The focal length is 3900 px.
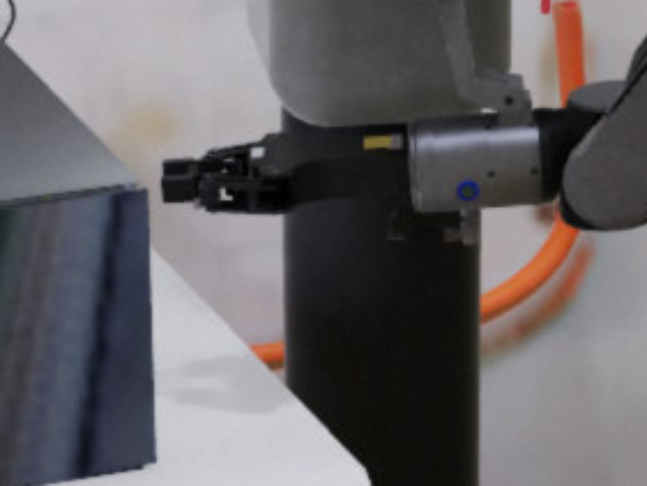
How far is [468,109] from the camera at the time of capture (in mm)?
2445

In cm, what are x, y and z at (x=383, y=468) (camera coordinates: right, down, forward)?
(3.9, 14.7, 254.5)

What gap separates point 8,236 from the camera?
2.221m

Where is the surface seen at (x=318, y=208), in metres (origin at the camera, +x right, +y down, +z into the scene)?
(-0.003, -0.022, 2.494)

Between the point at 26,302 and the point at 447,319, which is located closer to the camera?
the point at 26,302

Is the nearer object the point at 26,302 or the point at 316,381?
the point at 26,302

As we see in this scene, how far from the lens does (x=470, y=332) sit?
2.548m

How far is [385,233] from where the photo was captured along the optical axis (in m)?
2.485

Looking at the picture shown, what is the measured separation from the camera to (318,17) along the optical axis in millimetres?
2400

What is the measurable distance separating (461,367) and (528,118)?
0.278 metres

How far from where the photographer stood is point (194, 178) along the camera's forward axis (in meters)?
2.335

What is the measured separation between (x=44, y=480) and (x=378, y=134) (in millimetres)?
338

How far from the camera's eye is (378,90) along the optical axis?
2422mm

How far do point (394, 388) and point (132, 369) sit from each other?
0.960ft

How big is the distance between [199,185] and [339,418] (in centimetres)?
27.2

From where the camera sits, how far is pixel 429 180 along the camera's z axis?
231.6 centimetres

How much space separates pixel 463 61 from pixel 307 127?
202 millimetres

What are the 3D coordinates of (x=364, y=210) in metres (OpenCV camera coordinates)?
(0.026, -0.020, 2.481)

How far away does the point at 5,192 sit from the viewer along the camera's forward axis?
223.9cm

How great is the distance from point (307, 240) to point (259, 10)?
153 mm

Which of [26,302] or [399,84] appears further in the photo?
[399,84]
